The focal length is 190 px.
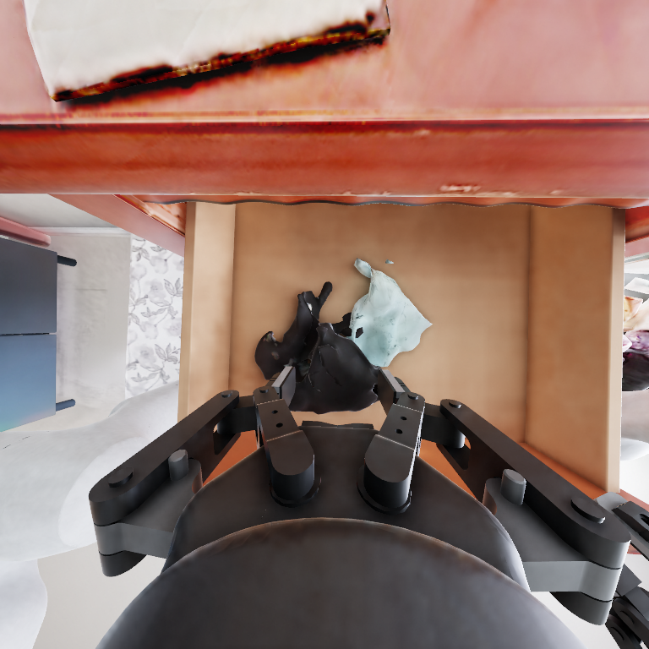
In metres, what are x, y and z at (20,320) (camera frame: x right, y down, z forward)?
(-1.390, -0.017, 0.862)

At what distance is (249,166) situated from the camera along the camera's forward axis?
0.232 ft

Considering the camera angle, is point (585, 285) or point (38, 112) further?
point (585, 285)

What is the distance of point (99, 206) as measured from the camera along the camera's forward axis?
135 millimetres

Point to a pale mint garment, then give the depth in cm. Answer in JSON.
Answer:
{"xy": [389, 332], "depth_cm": 19.6}

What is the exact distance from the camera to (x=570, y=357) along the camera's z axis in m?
0.175

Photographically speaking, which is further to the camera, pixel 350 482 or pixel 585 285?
pixel 585 285

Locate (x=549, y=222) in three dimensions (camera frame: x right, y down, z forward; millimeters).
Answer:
(235, -106, 196)

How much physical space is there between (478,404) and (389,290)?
168 mm

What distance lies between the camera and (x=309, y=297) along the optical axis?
0.717 feet

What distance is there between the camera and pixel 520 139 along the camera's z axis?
60mm

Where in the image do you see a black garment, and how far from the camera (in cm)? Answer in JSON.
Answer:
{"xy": [330, 380], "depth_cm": 17.5}

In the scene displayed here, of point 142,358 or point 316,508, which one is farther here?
point 142,358

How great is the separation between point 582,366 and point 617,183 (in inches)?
7.01

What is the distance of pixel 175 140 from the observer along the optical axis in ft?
0.214

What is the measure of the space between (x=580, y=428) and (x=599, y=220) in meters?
0.181

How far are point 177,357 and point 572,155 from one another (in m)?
0.753

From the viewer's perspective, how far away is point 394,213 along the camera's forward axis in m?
0.222

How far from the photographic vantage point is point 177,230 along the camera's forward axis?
0.169 meters
